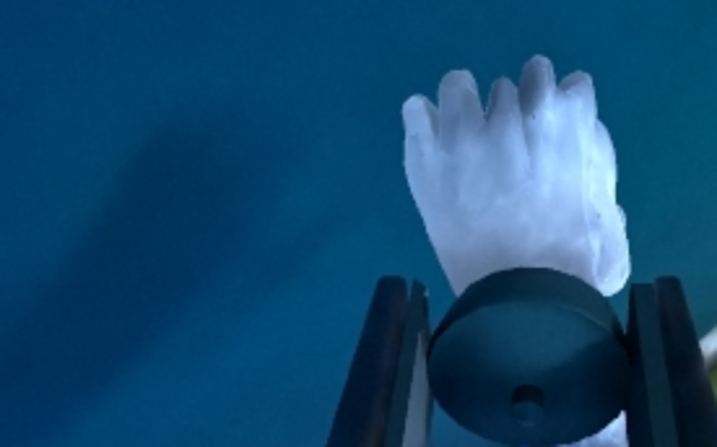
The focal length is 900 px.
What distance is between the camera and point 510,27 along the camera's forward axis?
0.185 m

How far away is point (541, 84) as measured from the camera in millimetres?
127

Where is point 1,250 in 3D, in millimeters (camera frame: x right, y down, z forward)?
(-63, 5, 181)

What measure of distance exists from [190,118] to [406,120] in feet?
0.183

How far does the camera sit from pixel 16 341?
200mm

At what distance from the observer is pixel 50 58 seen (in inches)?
6.10

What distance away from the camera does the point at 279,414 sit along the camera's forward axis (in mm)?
261

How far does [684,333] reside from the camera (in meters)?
0.108

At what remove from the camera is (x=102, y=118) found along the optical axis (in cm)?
16.7

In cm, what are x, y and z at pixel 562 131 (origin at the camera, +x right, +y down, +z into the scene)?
(2.9, -1.3, 12.6)

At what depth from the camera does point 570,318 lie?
0.371 feet

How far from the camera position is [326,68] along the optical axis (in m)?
0.176

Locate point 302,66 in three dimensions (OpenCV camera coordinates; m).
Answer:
(-0.010, -0.029, 0.173)

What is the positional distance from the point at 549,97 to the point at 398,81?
0.202 feet
